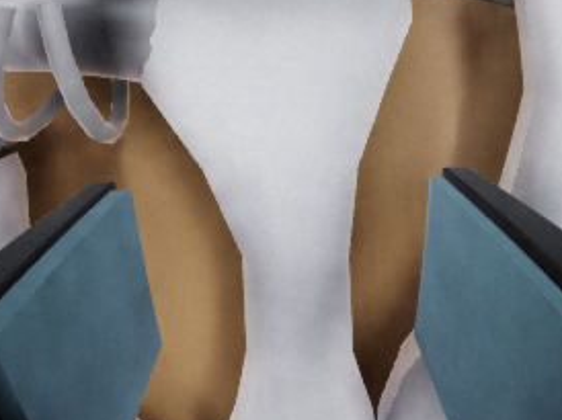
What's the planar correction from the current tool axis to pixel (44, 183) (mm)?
left: 55 millimeters; up: 6 millimeters
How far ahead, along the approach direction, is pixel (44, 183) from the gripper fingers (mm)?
30 millimeters
